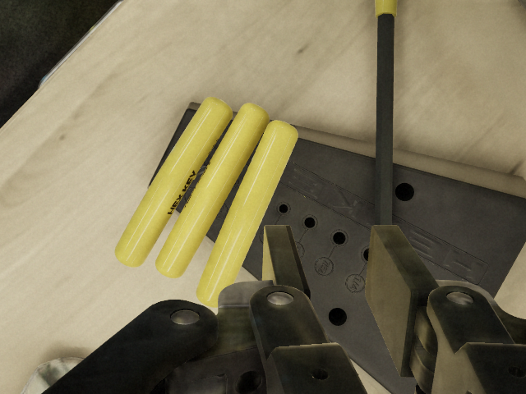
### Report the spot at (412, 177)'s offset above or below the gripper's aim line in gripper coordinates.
Down 35 millimeters

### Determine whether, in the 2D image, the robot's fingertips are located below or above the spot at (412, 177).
Below

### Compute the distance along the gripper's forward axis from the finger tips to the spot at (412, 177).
Approx. 165 millimeters

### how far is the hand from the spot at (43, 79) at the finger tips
Approx. 377 millimeters

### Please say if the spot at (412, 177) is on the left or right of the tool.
Right

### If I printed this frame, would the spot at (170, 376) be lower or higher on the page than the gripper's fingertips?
Lower

